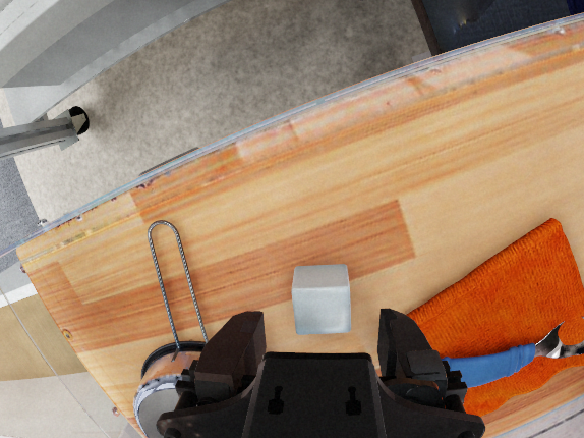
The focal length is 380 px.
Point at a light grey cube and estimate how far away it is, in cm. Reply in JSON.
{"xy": [316, 316], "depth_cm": 15.5}
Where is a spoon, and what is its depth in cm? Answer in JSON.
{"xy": [471, 375], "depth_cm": 17.0}
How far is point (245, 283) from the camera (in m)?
0.177
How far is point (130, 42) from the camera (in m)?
0.459
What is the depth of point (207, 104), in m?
0.670
